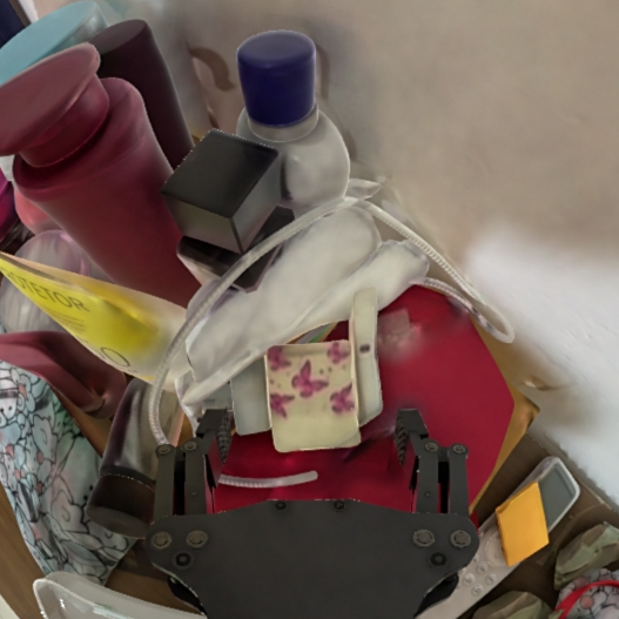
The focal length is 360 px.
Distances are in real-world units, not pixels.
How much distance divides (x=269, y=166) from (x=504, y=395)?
15.7 cm

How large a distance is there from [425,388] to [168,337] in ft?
0.392

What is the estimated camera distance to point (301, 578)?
0.068 meters

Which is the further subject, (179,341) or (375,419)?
(375,419)

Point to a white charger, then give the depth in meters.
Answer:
(289, 401), 0.146 meters

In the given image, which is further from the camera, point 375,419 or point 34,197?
point 375,419

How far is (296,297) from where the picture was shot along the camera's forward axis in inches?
5.80

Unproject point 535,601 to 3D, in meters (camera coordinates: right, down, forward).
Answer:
(0.164, 0.208, 0.161)

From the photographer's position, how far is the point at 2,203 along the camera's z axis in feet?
0.581

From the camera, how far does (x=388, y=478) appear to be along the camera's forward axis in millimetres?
154

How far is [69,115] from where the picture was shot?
0.262ft

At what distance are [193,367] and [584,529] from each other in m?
0.322

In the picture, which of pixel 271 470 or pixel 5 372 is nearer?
pixel 271 470

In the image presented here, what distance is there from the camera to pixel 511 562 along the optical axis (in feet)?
0.568

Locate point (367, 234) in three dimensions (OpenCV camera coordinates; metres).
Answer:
(0.027, -0.035, 0.163)

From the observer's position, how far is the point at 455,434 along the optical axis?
16.0cm

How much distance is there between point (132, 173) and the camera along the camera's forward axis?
0.110 metres

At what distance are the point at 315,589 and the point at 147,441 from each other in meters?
0.137
